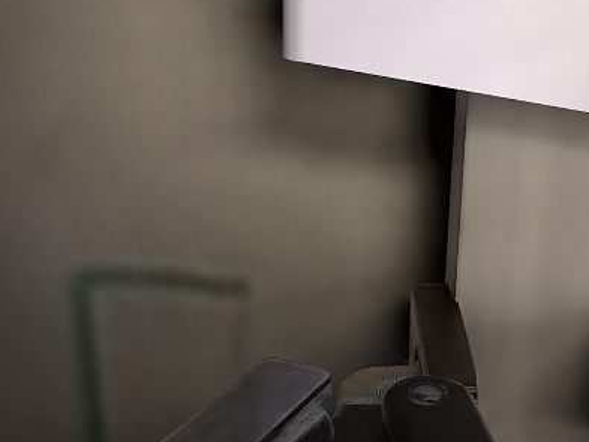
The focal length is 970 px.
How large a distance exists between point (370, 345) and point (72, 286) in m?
0.054

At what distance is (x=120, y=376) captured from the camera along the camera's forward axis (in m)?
0.179

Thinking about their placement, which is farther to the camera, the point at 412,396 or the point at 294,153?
the point at 294,153

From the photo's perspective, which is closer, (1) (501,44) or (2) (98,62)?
(1) (501,44)

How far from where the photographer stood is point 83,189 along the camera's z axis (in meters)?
0.168

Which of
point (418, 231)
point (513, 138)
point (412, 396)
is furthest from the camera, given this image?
point (418, 231)

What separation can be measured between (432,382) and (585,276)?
41 mm

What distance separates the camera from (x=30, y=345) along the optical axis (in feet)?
0.584

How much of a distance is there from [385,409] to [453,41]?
0.167ft

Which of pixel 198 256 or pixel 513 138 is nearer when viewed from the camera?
pixel 513 138

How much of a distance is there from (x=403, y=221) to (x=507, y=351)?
0.094 feet

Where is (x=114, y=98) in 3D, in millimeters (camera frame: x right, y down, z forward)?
(-30, -20, 162)

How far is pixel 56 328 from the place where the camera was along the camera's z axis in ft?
0.580

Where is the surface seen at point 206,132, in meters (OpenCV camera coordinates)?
(-0.015, -0.015, 0.163)

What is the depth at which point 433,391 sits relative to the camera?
0.121m

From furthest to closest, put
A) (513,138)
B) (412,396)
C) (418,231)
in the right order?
(418,231), (513,138), (412,396)

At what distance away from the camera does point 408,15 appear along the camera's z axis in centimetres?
13.1

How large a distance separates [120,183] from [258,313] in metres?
0.033

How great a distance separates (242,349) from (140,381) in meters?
0.020

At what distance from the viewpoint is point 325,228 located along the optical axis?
16.8 centimetres

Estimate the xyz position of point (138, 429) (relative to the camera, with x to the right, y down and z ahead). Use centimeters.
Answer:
(-2.9, 3.9, 18.3)

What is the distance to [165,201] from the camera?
0.168 meters

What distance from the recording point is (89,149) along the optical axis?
0.165 m
